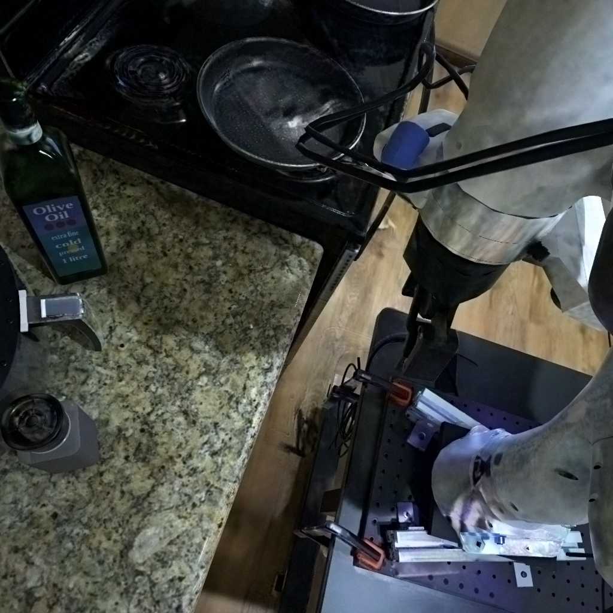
What's the depth to the small grey bottle at [81, 454]?
Maybe 50.8cm.
If you measured straight from the dark glass oil bottle at [65, 238] to the small grey bottle at [81, 454] with a ruler, what would you get?
Around 25.5cm.
For this image, is the camera closer to the spot at pixel [255, 595] or not, when compared with the spot at pixel [593, 473]?
No
At what distance from the camera does the spot at pixel [477, 206] appear?
Estimated at 27.4cm.
Of the spot at pixel [202, 228] and the dark glass oil bottle at [65, 238], which is a longer way from the camera?
My answer is the spot at pixel [202, 228].
